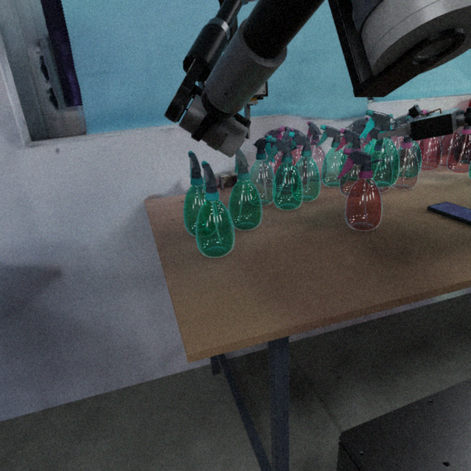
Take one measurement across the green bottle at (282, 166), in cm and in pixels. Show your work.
Physical size ≈ 19.3 cm
Endpoints: (281, 139), (286, 209)
Apparent size = √((286 - 281)² + (209 - 139)²) = 70 px
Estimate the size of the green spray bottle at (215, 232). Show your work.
Physical size ≈ 12.4 cm
Endpoints: (215, 200), (215, 257)
Apparent size = 257 - 200 = 57 px
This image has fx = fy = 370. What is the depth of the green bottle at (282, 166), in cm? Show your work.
Distance = focal length · physical size / apparent size = 370 · 19.3 / 70 = 102.0 cm
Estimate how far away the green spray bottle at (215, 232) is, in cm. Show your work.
Distance = focal length · physical size / apparent size = 370 · 12.4 / 57 = 80.5 cm
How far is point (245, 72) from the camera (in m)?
0.45
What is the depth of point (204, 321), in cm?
60.1
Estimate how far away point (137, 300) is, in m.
1.34
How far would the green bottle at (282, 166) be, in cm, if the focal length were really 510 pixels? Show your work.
Distance = focal length · physical size / apparent size = 510 · 19.3 / 70 = 140.6 cm
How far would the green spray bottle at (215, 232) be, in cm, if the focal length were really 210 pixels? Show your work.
Distance = focal length · physical size / apparent size = 210 · 12.4 / 57 = 45.7 cm
